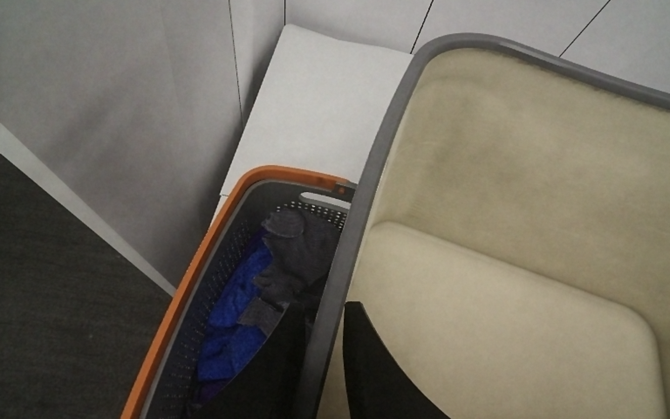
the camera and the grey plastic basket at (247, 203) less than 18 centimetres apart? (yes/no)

No

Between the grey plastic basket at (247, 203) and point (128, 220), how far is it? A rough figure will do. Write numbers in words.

Sixteen centimetres

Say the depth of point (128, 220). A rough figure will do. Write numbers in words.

Forty-one centimetres

